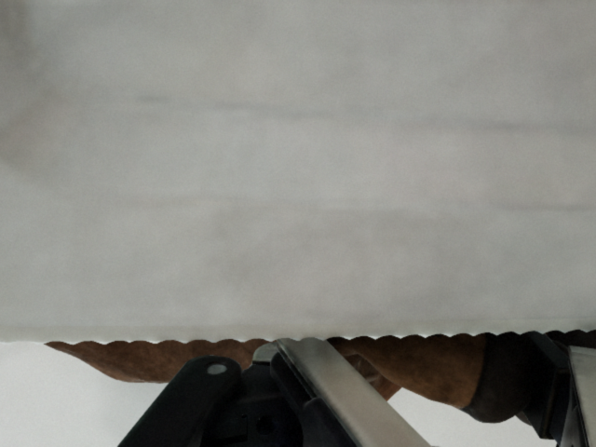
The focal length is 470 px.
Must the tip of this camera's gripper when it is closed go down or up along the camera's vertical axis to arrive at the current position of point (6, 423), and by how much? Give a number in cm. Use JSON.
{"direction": "down", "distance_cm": 7.1}

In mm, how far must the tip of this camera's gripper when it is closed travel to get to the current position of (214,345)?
75

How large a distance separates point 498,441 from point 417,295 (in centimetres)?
26.8

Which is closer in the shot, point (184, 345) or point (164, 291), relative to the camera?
point (164, 291)

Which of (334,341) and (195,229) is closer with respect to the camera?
(195,229)

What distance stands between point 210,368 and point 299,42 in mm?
75

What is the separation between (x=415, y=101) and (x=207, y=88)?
4.4 centimetres

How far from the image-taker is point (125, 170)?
0.09 meters

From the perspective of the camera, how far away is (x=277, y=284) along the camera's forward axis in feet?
0.32

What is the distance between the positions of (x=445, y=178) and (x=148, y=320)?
0.221 feet

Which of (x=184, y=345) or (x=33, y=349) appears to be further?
(x=33, y=349)

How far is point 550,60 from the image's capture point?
104mm

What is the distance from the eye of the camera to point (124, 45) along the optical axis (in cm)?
9.1

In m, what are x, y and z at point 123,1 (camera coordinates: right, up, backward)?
(-0.033, 0.042, -0.089)

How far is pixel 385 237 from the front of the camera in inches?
3.84

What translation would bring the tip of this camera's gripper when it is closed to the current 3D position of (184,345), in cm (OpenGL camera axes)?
(-8.3, -1.3, -2.3)

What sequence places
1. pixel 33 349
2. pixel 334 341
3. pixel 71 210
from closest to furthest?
1. pixel 71 210
2. pixel 334 341
3. pixel 33 349

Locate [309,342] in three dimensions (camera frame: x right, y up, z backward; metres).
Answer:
(0.003, -0.028, -0.112)

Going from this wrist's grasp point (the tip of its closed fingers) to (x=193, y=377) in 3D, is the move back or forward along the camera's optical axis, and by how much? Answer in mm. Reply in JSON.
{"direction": "back", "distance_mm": 60}

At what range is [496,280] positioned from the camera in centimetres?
10.3

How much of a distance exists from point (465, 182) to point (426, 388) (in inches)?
2.75

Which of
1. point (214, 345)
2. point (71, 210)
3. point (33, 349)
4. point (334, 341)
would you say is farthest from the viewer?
point (33, 349)

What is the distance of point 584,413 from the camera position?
86mm

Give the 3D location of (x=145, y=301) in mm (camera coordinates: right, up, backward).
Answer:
(-30, -15, -93)

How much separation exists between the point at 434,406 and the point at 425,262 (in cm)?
23.2

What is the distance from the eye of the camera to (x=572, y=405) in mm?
104

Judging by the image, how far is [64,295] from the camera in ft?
0.30
